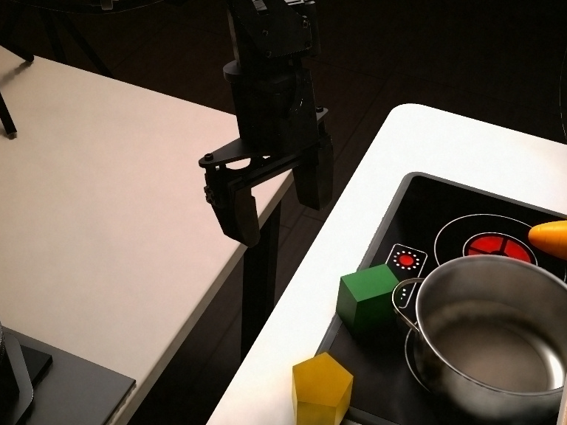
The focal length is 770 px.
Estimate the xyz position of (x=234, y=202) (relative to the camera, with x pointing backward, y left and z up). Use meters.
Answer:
(-0.462, 0.029, 0.006)

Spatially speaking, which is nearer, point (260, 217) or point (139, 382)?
point (139, 382)

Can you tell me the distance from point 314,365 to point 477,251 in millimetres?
212

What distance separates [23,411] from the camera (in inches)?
24.86

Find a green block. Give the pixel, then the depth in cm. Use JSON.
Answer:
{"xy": [367, 298], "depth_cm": 54.0}

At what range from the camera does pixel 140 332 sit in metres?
0.718

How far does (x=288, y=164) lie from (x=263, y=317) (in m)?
0.640

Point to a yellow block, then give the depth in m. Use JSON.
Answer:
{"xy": [328, 378], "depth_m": 0.485}

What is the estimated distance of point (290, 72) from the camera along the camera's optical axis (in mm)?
446

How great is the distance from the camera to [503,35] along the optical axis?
210.1 cm

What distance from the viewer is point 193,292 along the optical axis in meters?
0.759

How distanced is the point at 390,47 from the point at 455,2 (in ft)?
1.167

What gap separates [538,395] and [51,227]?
0.538 m

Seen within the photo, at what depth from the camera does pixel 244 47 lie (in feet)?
1.450

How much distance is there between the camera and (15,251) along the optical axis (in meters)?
0.787

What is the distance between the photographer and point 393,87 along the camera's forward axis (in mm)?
1868

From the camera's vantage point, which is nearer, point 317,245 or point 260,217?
point 317,245

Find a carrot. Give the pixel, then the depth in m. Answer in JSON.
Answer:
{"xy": [564, 237], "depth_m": 0.613}

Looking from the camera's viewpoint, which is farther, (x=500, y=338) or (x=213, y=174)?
(x=500, y=338)

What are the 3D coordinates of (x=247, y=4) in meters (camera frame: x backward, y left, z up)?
(-0.424, 0.020, 0.114)
